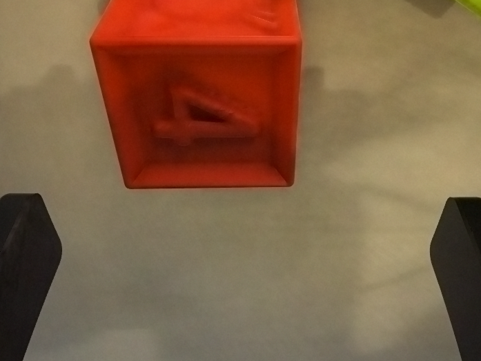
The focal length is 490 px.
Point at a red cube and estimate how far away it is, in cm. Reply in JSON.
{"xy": [223, 47], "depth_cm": 12.4}
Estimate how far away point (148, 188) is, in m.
0.15
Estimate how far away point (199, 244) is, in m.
0.26
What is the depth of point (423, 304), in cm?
30.5
